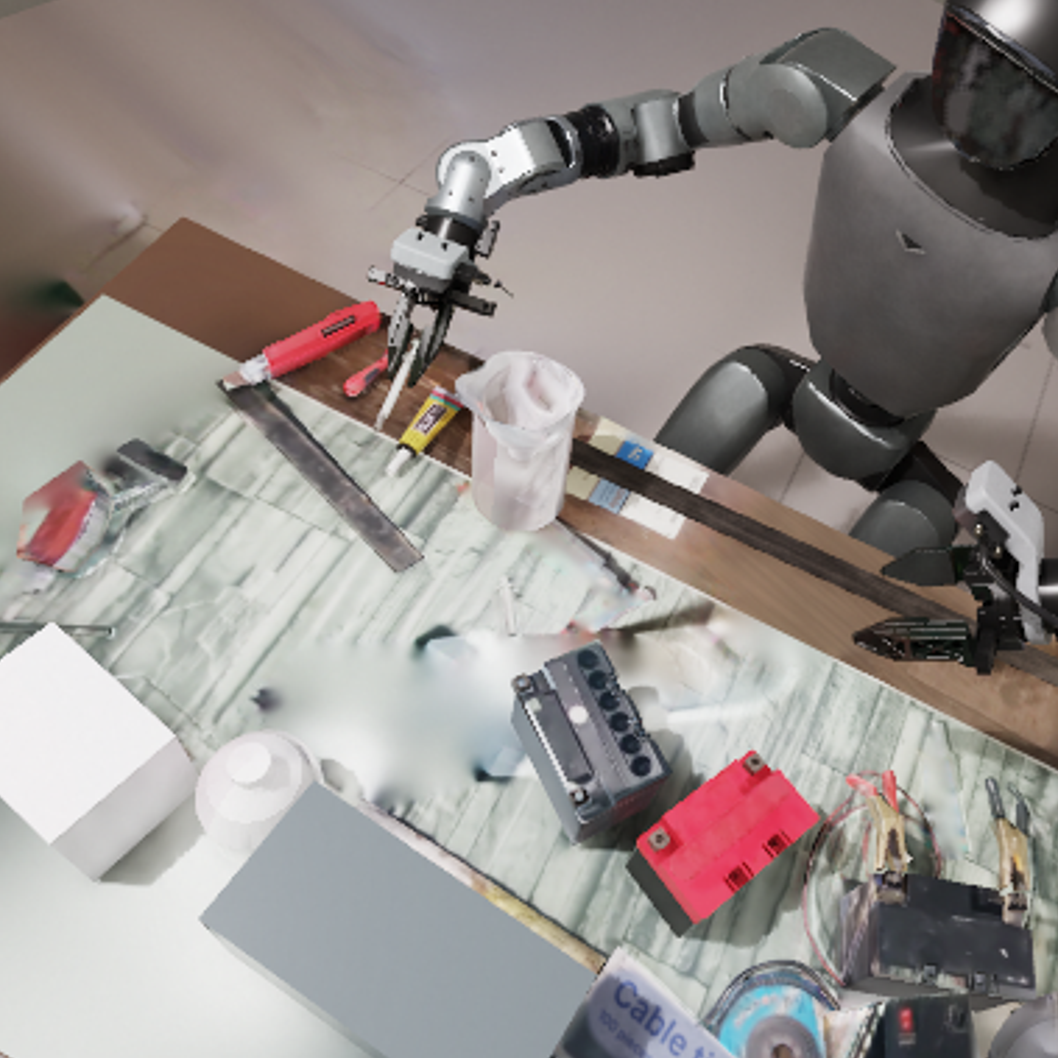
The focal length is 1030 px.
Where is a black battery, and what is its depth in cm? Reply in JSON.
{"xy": [911, 936], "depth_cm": 70.4}
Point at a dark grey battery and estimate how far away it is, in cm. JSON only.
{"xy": [565, 729], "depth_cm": 72.3}
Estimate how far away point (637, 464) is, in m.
0.979
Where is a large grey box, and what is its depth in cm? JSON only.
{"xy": [467, 984], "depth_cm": 61.3}
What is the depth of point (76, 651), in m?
0.686
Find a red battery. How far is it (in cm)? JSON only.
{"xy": [662, 841], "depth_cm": 70.7}
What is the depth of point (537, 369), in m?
0.844
